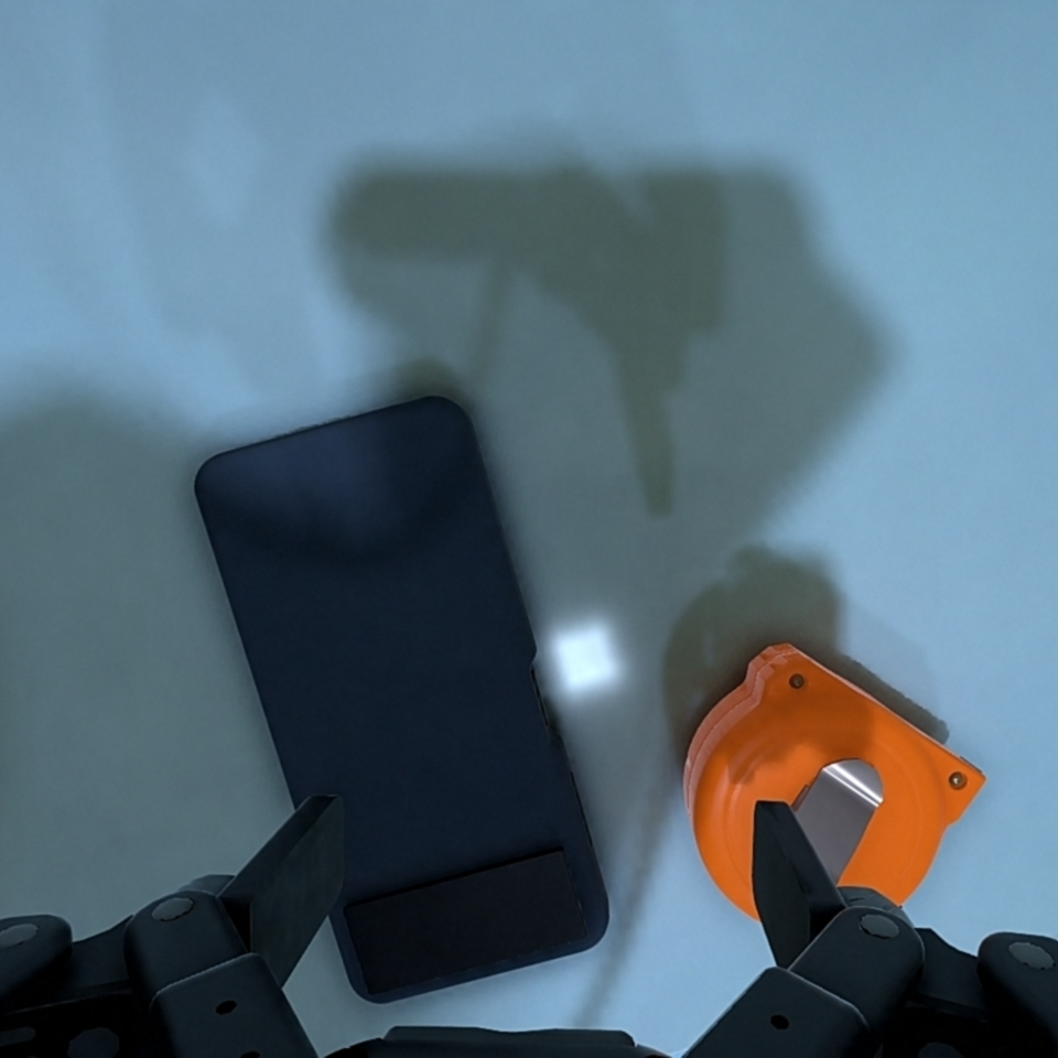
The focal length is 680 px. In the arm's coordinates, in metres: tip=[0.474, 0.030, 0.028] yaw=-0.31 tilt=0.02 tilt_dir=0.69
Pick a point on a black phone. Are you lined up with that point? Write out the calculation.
Black phone: at (433, 882)
Where the gripper would land: (562, 734)
Offset right in the image ≈ -0.036 m
Offset up in the image ≈ -0.040 m
Image right, in the arm's axes = (cos(yaw), sin(yaw)) = (cos(-0.31), sin(-0.31)) = (0.952, -0.305)
Image up, in the arm's axes = (-sin(yaw), cos(yaw)) = (0.305, 0.952)
Move = offset right × image right + offset up × image up = -0.036 × (0.952, -0.305) + (-0.040) × (0.305, 0.952) = (-0.046, -0.027) m
Target = tip + move = (0.474, 0.030) + (-0.046, -0.027) = (0.428, 0.003) m
Length of the move = √((-0.046)² + (-0.027)²) = 0.053 m
Lined up (within 0.02 m)? 0.053 ≥ 0.02, so no
